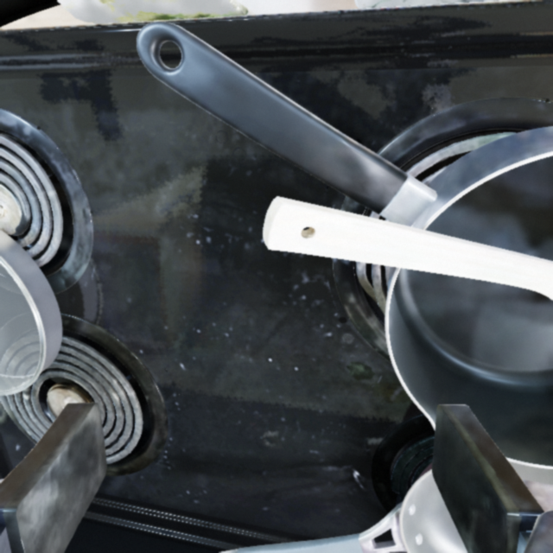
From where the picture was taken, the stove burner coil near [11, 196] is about 42.4 centimeters away.
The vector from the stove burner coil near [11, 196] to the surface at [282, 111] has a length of 31.5 centimeters.
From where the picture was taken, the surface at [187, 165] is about 38.1 centimeters away.
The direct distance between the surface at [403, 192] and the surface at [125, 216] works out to 26.5 centimeters.
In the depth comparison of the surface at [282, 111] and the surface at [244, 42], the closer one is the surface at [282, 111].
